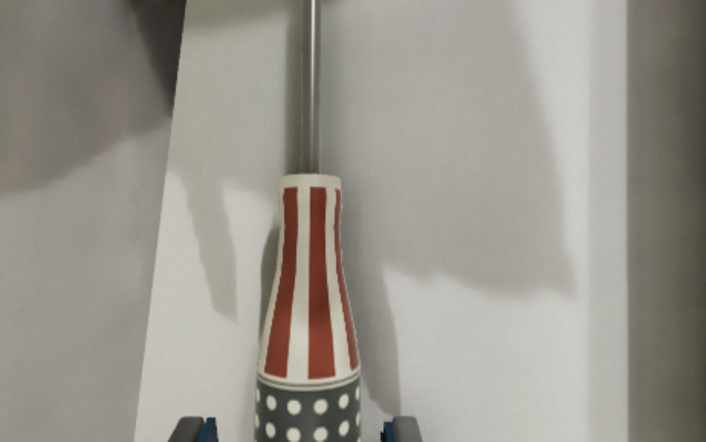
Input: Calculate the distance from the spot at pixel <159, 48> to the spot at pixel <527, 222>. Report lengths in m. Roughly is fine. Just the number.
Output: 0.17
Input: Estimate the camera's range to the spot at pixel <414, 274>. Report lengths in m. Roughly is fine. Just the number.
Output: 0.11
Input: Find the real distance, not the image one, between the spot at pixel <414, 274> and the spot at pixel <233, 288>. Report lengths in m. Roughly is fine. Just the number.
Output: 0.07
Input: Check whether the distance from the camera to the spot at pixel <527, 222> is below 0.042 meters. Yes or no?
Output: No.
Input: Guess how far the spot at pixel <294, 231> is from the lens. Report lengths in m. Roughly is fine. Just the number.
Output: 0.10
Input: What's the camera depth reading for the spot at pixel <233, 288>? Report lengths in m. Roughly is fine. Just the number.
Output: 0.13
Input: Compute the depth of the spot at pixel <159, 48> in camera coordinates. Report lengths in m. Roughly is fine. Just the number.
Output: 0.17
